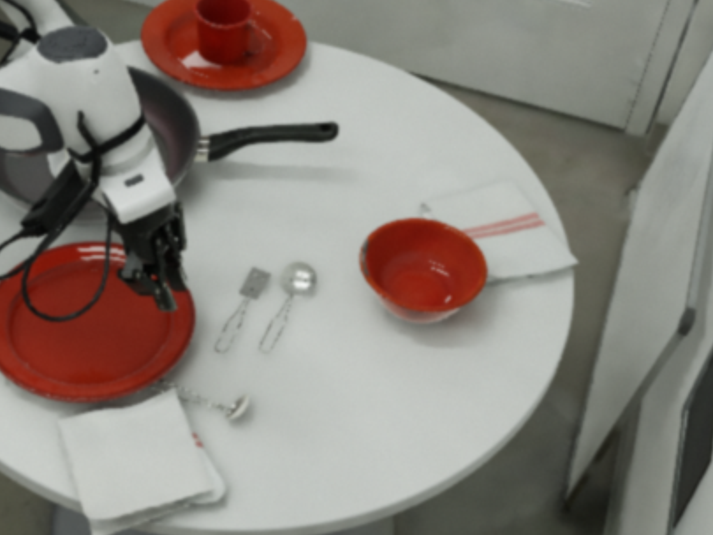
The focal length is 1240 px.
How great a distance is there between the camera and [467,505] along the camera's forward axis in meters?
2.303

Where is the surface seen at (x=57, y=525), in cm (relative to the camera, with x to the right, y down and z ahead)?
(-52.2, 45.0, 217.0)

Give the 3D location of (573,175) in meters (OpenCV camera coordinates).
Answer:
(0.518, -0.221, 2.972)

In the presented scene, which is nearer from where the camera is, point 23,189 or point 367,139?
point 23,189

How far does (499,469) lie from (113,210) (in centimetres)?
126.7

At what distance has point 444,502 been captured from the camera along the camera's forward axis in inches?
90.68

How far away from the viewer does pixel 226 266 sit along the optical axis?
1654 millimetres

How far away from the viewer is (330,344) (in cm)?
158.1

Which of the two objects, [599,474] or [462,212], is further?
[599,474]

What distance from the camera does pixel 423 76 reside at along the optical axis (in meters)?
3.172

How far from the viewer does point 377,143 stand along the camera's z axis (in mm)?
1856

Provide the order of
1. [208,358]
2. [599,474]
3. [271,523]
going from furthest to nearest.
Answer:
[599,474] → [208,358] → [271,523]

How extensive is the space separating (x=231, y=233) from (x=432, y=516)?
83.0 centimetres

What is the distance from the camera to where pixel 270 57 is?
6.458ft

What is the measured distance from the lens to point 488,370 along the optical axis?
5.179 ft

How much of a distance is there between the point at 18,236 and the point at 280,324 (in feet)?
1.238

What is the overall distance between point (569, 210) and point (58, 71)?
182.4 cm

